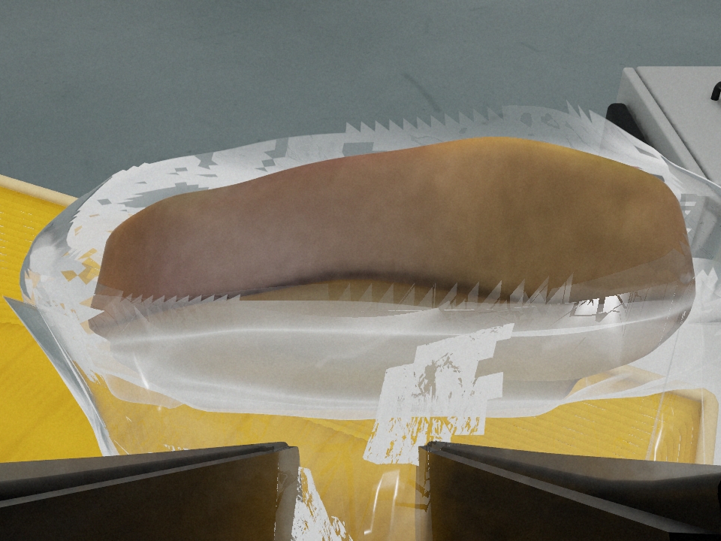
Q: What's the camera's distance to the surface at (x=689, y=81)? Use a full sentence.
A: Along the camera's viewing axis, the surface at (x=689, y=81) is 1435 mm out.
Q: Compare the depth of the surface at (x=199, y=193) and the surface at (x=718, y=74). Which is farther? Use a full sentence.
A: Of the surface at (x=199, y=193) and the surface at (x=718, y=74), the one with the larger depth is the surface at (x=718, y=74).
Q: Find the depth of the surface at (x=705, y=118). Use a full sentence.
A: The surface at (x=705, y=118) has a depth from the camera of 1310 mm.
